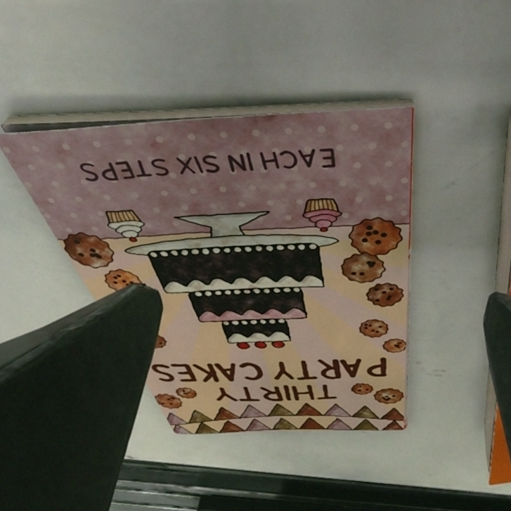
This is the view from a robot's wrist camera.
Does the TCP fall short of the surface at column 199, row 112 after 3 in along its heading?
Answer:
nope
Whether the surface at column 199, row 112 is to the gripper's right.
Answer:
nope
Are my finger tips less than 6 in off from the surface at column 263, row 285?
Answer:
yep
fingertips to the surface at column 215, row 91 under 5 in?
Answer:
yep
